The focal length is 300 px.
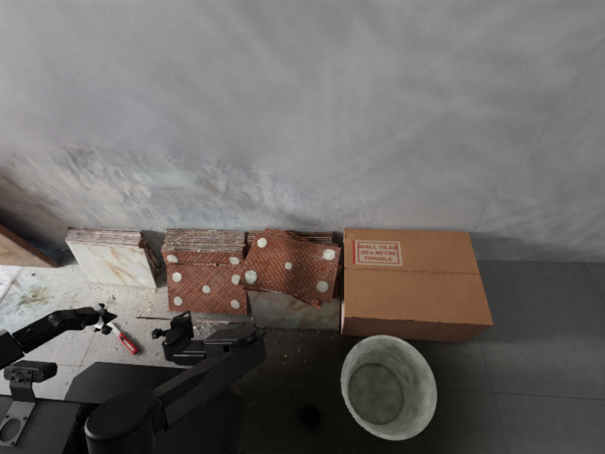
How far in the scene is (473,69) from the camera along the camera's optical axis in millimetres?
758

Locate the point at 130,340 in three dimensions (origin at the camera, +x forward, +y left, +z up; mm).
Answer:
(1429, 821, -539)

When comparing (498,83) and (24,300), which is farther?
(24,300)

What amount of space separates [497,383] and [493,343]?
0.530 feet

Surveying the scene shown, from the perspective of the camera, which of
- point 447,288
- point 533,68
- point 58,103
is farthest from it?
point 447,288

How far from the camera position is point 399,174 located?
1081 mm

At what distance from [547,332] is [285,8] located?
1.610 metres

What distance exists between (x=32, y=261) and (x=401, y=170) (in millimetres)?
1956

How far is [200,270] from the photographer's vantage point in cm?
144.8

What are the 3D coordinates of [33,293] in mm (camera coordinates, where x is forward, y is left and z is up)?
(1602, 1440, -356)

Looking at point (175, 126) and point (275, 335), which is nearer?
point (175, 126)

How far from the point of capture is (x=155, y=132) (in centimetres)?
98.8

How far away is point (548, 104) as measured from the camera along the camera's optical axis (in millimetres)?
822

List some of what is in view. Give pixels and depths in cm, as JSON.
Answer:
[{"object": "brown cardboard box", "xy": [394, 284], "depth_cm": 120.1}, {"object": "marble tile", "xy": [118, 260], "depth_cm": 150.3}, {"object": "brown tile", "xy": [219, 294], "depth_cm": 145.4}, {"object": "bucket", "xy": [387, 391], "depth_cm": 123.4}]

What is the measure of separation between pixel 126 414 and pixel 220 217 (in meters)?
0.857

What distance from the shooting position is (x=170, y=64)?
0.795 m

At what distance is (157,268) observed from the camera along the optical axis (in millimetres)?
1619

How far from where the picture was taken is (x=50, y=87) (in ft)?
2.873
